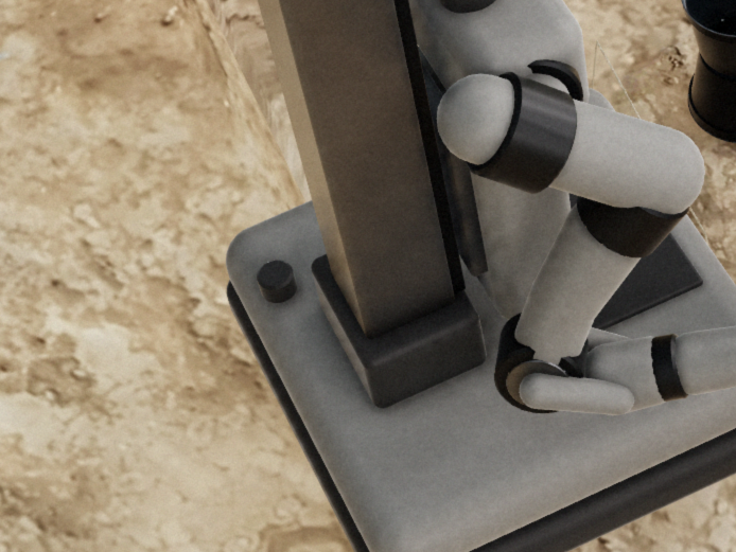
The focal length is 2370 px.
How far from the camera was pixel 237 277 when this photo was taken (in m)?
2.613

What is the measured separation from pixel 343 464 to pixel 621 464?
0.935ft

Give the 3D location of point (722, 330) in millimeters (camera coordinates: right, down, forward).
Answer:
(341, 52, 2279)

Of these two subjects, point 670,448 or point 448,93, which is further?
point 670,448

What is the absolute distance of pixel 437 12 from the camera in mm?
2167

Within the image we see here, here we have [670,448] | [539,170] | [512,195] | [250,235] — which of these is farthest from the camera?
[250,235]

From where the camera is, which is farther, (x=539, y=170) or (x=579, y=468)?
(x=579, y=468)

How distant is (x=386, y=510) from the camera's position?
2.385 metres

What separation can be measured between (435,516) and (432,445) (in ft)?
0.267

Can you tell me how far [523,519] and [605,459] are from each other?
0.103 m

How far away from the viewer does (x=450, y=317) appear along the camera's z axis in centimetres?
240.7

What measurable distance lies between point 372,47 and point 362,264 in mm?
289

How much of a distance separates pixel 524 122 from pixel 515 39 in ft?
0.327

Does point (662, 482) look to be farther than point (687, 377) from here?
Yes

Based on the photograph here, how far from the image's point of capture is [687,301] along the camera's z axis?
2.479m

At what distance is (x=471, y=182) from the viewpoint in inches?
89.43

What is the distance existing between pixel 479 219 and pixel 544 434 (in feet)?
0.806

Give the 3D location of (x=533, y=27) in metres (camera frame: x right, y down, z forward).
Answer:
(0.149, -0.223, 2.125)

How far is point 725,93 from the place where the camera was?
2806mm

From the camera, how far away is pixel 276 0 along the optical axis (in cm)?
202.2

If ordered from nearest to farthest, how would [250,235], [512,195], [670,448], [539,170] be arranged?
[539,170]
[512,195]
[670,448]
[250,235]

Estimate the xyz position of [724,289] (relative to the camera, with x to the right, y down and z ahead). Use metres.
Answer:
(0.374, 0.014, 2.486)

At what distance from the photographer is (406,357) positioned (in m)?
2.401
